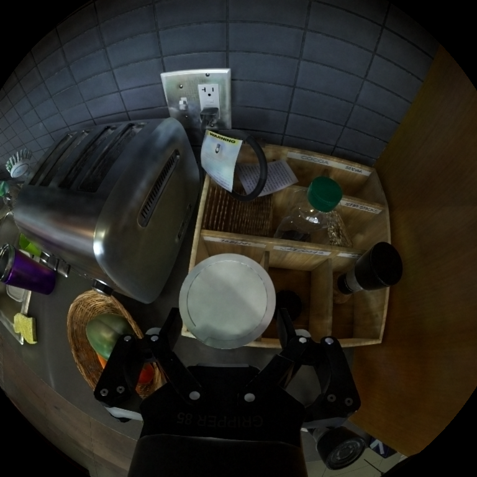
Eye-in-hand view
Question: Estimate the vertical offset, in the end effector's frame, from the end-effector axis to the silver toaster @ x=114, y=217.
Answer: 8.5 cm up.

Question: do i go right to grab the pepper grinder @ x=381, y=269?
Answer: Yes.

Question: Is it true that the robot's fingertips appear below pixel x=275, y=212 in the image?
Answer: Yes.

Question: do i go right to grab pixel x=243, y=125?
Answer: Yes.

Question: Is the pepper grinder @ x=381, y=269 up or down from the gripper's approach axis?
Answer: Up.

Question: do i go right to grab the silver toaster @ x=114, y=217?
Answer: No.

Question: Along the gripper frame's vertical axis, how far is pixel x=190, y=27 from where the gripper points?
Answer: 33.8 cm up.

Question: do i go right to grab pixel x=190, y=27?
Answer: No.

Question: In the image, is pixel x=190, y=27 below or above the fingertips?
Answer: Above.

